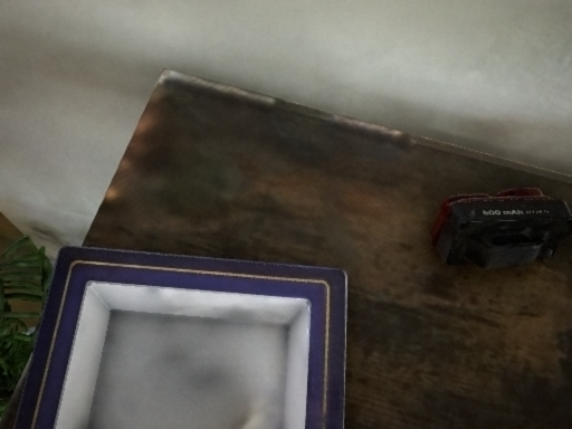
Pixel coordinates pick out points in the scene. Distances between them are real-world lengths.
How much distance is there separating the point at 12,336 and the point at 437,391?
20.96 inches

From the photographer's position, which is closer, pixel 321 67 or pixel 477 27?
pixel 477 27

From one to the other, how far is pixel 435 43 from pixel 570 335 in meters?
0.17

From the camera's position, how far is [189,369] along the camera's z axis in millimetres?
259

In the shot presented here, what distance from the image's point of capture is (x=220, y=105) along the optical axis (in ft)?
1.07

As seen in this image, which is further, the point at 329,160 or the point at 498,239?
the point at 329,160

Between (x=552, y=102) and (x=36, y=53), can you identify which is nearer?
(x=552, y=102)

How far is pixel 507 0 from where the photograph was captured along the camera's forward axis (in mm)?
228

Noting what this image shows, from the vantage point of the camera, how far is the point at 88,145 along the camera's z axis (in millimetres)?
471

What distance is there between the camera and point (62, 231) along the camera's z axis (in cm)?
74.2

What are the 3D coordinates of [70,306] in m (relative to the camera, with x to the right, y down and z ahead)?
(-0.099, 0.043, 0.249)

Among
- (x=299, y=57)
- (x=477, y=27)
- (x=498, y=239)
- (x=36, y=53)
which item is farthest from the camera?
(x=36, y=53)

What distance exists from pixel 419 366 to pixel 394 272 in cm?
5.0

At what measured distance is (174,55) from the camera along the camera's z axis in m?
0.32

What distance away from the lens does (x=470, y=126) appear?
307 mm

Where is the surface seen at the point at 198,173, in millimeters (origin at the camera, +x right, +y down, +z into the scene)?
(-50, -23, 307)

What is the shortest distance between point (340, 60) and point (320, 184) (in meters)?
0.07

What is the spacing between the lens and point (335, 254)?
291 millimetres

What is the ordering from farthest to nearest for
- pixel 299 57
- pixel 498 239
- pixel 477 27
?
pixel 299 57 > pixel 498 239 > pixel 477 27

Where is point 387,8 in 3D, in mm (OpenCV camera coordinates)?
(47, -96, 249)

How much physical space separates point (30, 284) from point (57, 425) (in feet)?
1.50

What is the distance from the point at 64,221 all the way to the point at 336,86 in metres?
0.51

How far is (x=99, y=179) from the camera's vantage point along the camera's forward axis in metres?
0.53
